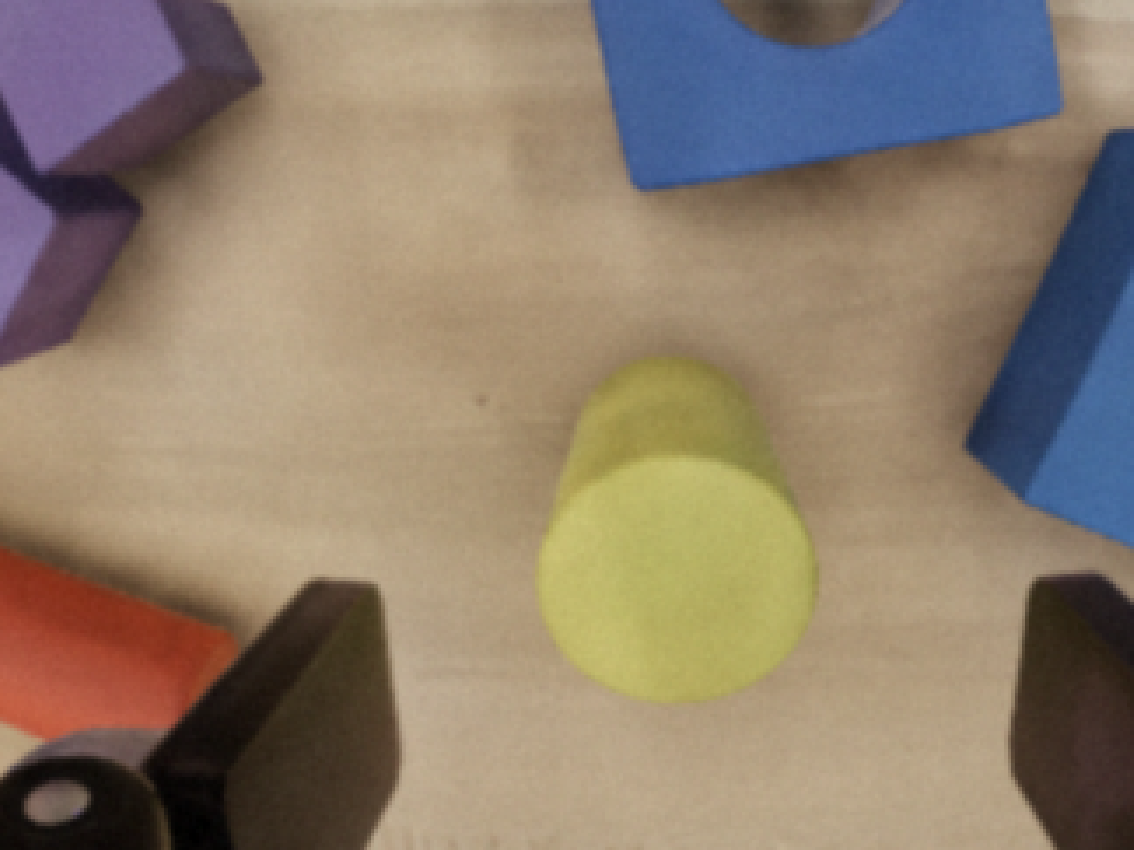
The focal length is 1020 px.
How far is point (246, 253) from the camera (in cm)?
20.3
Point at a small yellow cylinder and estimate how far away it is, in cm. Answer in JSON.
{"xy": [670, 477], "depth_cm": 13.1}
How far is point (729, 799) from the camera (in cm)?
22.0
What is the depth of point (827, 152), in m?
0.163
